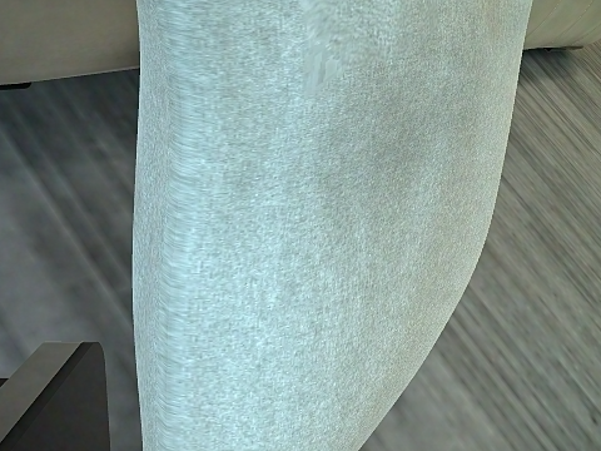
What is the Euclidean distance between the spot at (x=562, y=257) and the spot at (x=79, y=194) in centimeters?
68.2 centimeters

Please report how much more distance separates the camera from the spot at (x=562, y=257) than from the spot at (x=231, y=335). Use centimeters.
68.0 centimeters

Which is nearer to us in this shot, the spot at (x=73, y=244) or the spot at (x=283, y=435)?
The spot at (x=283, y=435)

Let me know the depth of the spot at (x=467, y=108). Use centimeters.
30.0 centimeters

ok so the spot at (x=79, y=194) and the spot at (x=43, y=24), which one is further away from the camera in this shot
The spot at (x=79, y=194)

